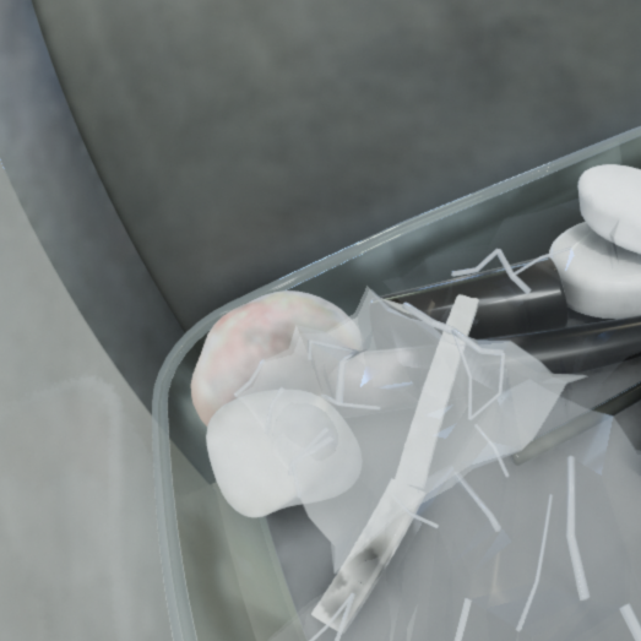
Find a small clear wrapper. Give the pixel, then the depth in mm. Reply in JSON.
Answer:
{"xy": [357, 401], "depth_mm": 97}

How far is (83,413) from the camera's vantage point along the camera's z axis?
91mm

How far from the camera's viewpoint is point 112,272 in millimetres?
225

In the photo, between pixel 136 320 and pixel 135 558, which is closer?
pixel 135 558

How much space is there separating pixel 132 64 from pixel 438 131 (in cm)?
9.2

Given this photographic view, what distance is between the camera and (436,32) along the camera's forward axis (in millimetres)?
121

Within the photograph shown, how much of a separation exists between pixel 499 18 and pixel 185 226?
113 millimetres

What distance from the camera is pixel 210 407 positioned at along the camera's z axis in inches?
4.90

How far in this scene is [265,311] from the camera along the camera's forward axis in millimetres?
129

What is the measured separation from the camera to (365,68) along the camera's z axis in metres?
0.124

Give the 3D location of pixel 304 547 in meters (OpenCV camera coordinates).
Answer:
(-0.006, 0.053, 0.109)

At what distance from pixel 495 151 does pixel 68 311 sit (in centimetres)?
13.4

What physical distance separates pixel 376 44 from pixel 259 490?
11.6 centimetres

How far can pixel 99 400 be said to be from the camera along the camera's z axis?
0.331 feet

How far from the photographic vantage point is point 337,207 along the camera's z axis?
145mm

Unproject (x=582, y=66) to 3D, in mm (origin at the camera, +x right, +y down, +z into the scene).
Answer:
(88, -88, 136)

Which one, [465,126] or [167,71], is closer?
[167,71]

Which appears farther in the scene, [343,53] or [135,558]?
[343,53]
